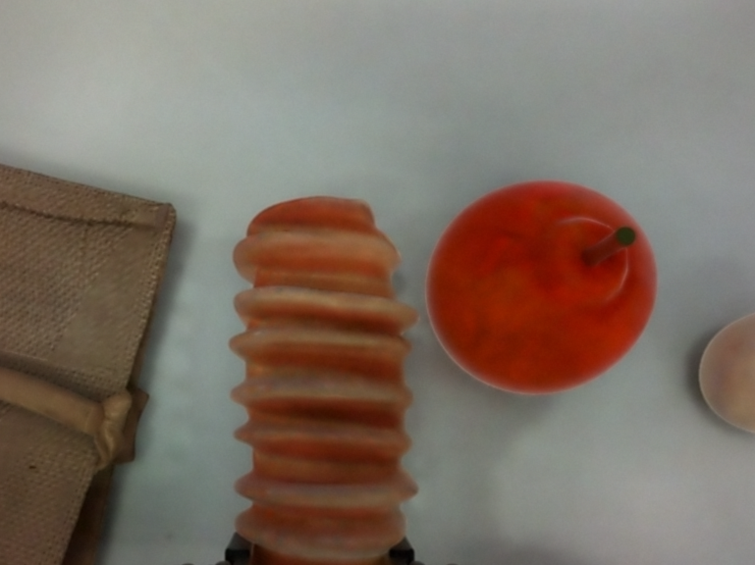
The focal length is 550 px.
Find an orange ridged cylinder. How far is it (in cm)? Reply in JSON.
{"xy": [304, 526], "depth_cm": 16.9}
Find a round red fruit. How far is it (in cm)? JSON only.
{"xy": [573, 276], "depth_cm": 17.3}
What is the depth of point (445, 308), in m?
0.20
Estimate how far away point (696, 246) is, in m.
0.26
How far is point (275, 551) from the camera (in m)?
0.17
